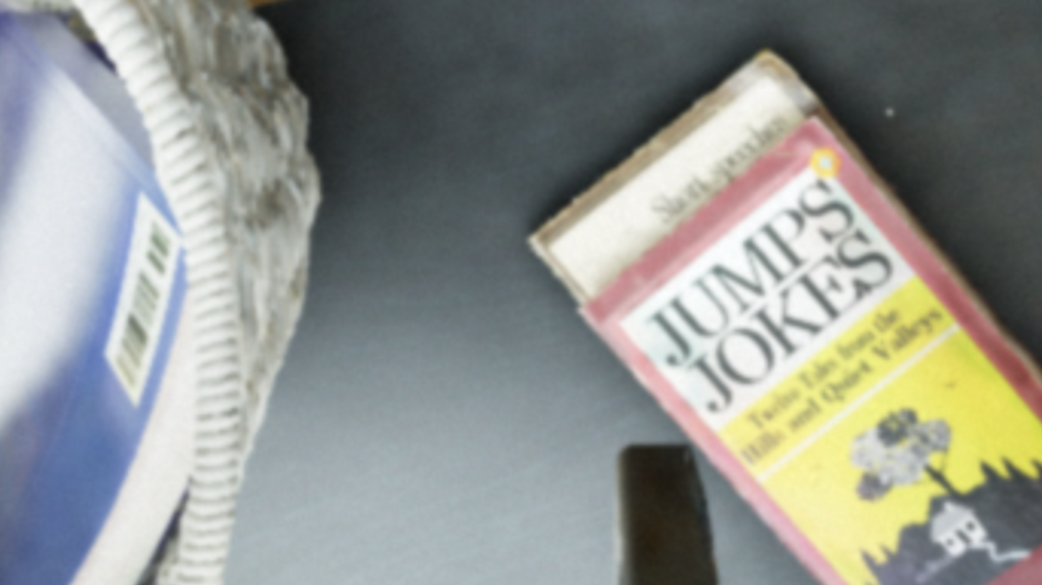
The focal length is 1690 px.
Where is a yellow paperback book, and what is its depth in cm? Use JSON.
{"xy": [821, 373], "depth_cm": 56.3}
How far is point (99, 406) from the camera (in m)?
0.401
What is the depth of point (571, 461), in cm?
60.6
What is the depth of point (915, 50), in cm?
56.7
